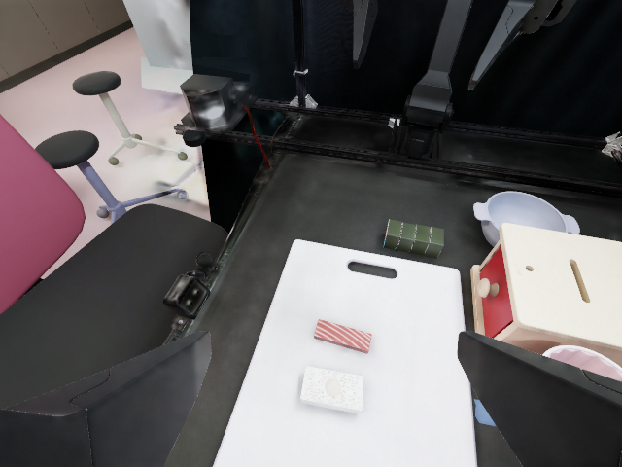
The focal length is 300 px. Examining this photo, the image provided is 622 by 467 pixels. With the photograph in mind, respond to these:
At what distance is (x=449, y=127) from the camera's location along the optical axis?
0.737 meters

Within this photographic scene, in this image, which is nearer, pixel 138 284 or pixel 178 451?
pixel 178 451

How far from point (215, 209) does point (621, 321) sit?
47.53 inches

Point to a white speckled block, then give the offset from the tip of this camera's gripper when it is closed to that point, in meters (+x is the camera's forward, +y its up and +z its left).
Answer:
(326, 383), offset (0.244, -0.137, -0.010)

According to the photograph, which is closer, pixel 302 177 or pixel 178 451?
pixel 178 451

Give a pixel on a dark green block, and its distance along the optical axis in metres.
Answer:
(418, 242), 0.476 metres

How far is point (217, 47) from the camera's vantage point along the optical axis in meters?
0.823

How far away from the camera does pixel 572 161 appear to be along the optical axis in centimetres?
65.2

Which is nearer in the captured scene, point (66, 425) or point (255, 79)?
point (66, 425)

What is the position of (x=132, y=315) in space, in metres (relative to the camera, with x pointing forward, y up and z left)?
(0.668, -0.185, 0.403)

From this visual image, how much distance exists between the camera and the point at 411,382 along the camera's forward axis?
36.9 cm

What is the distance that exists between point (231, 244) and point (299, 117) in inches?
17.31

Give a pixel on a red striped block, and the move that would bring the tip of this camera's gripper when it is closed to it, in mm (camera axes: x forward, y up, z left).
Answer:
[342, 332], offset (296, -94, -35)

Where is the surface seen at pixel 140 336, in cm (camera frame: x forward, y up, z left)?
(63.8, -22.1, 36.7)

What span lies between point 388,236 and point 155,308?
54.7 cm

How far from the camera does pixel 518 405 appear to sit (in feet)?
0.251

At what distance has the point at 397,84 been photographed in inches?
29.09

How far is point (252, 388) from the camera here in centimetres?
36.9

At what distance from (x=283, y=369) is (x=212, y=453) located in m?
0.116

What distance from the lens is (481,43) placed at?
627 mm
